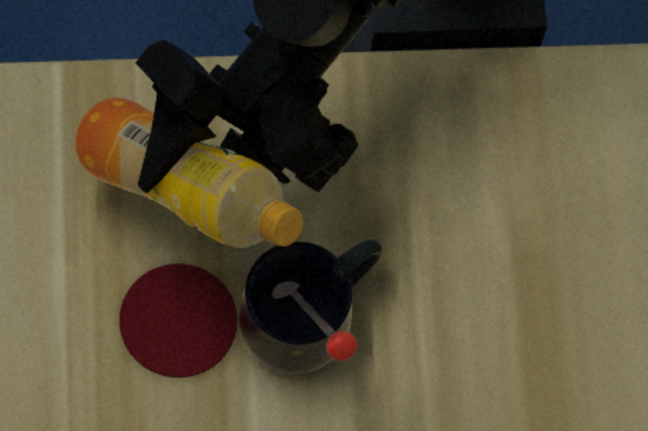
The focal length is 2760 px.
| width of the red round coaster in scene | 0.3 feet |
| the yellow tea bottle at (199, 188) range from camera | 6.5 feet |
